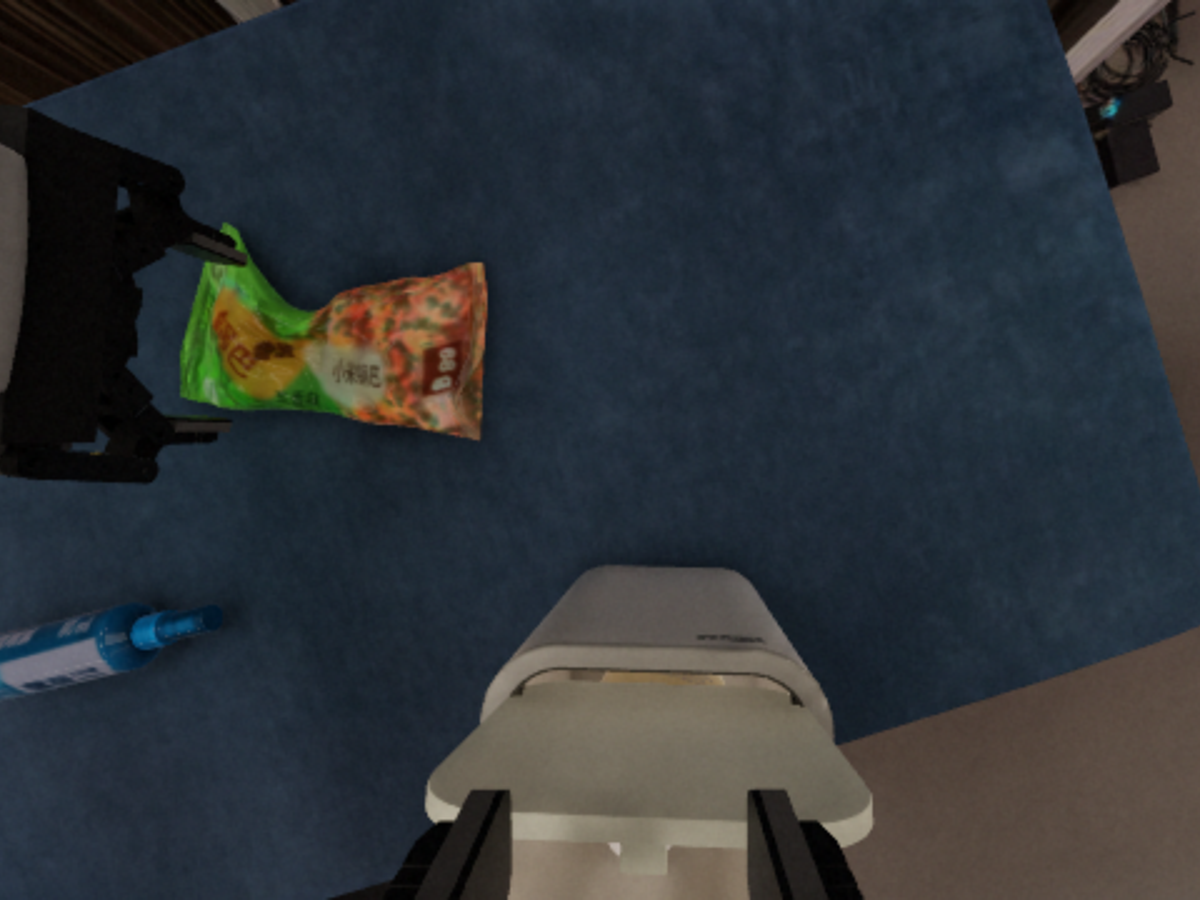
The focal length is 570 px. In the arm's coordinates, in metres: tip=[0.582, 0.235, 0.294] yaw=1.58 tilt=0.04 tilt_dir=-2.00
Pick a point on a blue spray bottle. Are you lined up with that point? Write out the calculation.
Blue spray bottle: pixel (83, 638)
Where the gripper would land: (662, 547)
Gap right in the image ≈ -0.369 m
Gap up in the image ≈ -0.053 m
Image right, in the arm's axes = (cos(yaw), sin(yaw)) = (cos(1.58), sin(1.58)) = (-0.009, 1.000)
Image up, in the arm's axes = (-sin(yaw), cos(yaw)) = (-1.000, -0.009)
Move = gap right × image right + gap up × image up = -0.369 × (-0.009, 1.000) + (-0.053) × (-1.000, -0.009) = (0.056, -0.369) m
Goal = tip + move = (0.582, 0.235) + (0.056, -0.369) = (0.638, -0.134) m
Length of the move = √(0.056² + (-0.369)²) = 0.373 m
Lined up (within 0.02 m)? 0.373 ≥ 0.02, so no
